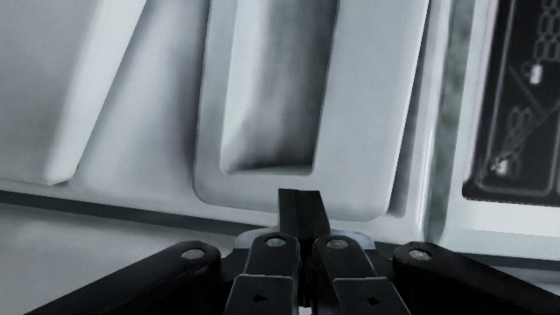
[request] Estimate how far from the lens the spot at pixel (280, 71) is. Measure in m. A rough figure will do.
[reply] about 0.23 m
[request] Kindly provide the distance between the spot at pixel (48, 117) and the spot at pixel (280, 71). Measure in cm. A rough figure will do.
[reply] about 11 cm
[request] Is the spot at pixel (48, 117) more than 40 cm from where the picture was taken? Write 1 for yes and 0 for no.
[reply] 0
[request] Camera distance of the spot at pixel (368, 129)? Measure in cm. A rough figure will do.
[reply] about 21 cm
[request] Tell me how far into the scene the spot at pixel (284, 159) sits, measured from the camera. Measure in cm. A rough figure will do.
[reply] about 24 cm
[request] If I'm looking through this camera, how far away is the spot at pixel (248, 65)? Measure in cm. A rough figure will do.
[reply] about 22 cm
